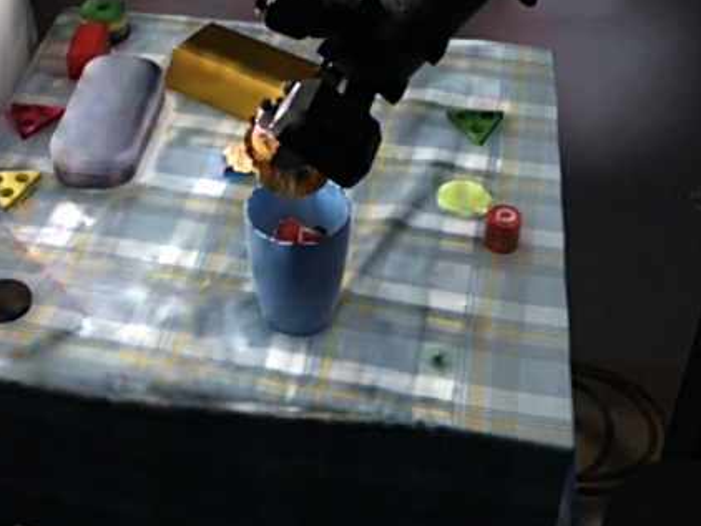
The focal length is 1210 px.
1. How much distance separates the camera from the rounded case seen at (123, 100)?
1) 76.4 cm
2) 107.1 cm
2
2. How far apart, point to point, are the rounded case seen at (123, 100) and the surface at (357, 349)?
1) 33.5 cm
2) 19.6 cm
1
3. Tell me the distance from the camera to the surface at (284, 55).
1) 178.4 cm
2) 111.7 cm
2
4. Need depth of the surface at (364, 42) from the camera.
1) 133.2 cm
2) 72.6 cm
2
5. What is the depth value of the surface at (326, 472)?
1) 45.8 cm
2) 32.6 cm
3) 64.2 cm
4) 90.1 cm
4
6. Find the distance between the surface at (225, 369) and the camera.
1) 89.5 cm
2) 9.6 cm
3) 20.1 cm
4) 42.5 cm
1
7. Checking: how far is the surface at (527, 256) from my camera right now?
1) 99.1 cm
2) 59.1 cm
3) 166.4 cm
1
